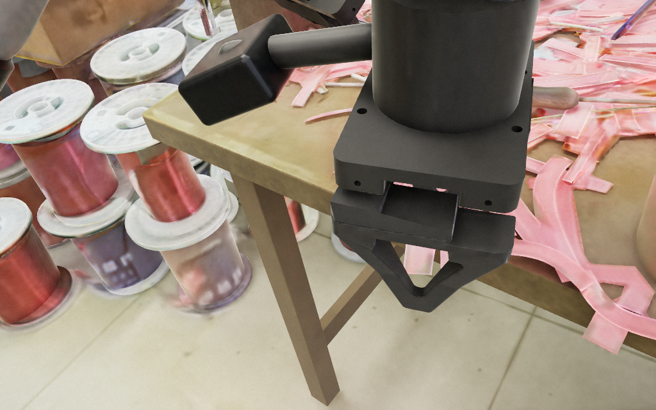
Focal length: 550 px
> Find which of point [562, 252] and the wire spool at [212, 264] lies farther from the camera.
the wire spool at [212, 264]
> Guess how far point [261, 81] is from the lens. [inches] Roughly is fine.
around 8 in
> Is point [8, 179] less than 30 in from the camera? (Y/N)
N
> Find the distance between point [36, 136] and the camera. [inches] Roughly is fine.
around 38 in
> I want to know how far point [81, 189] is from the camera. [inches] Roughly is fine.
around 44 in
> What depth would a depth sensor at the camera report for point [601, 61]? [inches] Roughly is fine.
around 20 in
> how far away is point [205, 182] from the camera in this shot
[inches] Roughly is fine.
around 45 in
> Can you measure the wire spool at [212, 264] to point [562, 252]? [inches] Roughly is fine.
around 35 in
